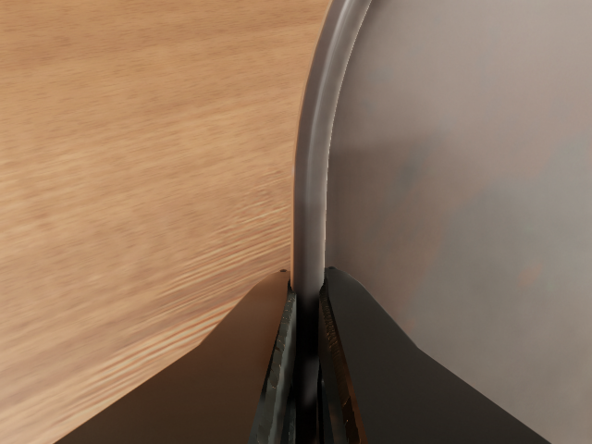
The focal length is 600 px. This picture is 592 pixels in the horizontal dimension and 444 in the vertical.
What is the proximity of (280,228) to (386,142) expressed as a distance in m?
0.199

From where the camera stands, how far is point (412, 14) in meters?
0.094

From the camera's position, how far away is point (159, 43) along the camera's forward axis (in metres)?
0.314

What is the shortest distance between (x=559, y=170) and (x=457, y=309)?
0.128 ft

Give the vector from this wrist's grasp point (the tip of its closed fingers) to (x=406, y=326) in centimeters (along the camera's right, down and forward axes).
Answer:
(2.1, 0.7, 2.4)

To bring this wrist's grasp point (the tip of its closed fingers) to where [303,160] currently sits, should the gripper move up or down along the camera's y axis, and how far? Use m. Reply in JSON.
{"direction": "up", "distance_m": 0.021}

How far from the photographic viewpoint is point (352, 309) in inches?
2.84

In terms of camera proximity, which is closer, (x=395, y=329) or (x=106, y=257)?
(x=395, y=329)

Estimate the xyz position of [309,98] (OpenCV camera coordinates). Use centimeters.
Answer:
(0.2, -1.4, 6.8)

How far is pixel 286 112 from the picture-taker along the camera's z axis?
0.328 m

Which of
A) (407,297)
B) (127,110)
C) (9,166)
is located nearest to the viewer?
(407,297)

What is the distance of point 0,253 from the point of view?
243mm

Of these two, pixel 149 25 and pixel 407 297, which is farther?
pixel 149 25

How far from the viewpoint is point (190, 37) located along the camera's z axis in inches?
12.73

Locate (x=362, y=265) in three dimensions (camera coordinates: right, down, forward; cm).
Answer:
(1.2, 0.8, 10.8)

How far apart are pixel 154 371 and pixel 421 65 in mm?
189

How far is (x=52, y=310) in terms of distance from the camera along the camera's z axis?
9.52 inches

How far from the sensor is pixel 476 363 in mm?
143

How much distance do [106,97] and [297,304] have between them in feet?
0.789

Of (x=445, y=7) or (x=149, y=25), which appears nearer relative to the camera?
(x=445, y=7)

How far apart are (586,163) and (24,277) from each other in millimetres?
207

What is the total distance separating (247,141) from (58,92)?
9.3 cm

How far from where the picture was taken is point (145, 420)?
4.5 centimetres

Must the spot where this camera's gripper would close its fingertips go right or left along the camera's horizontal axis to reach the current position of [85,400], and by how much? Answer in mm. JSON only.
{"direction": "left", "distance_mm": 83}

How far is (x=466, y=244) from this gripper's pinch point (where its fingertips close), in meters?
0.044

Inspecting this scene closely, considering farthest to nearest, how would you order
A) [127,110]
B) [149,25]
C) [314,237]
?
1. [149,25]
2. [127,110]
3. [314,237]

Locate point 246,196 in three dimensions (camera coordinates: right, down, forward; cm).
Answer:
(-2.4, -1.3, 29.8)
